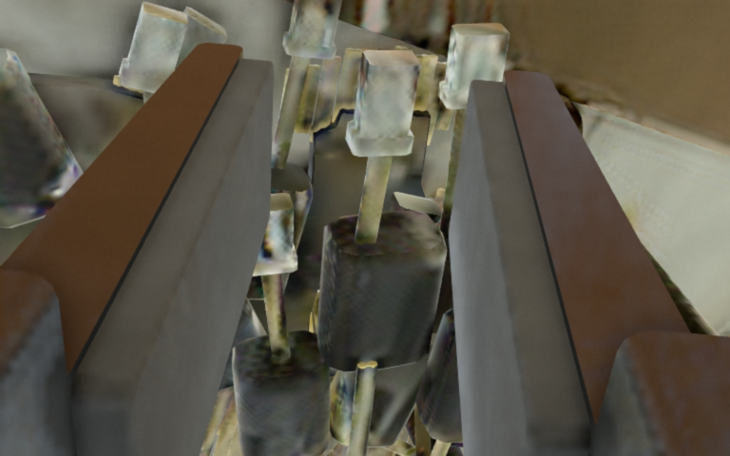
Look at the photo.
direct distance the cable harness at (382, 332)–the spot at pixel (503, 303): 2.8 in
less depth (the spot at pixel (528, 53) vs the spot at pixel (503, 303)): the spot at pixel (503, 303)
depth of the cable harness at (382, 332): 4.7 in
depth at the spot at pixel (542, 318): 1.9 in
the spot at pixel (342, 162) camera range: 5.6 in
sensor-to-spot at pixel (252, 183) distance: 3.0 in
sensor-to-spot at pixel (162, 159) distance: 2.4 in
depth reading for the spot at pixel (464, 367): 2.6 in
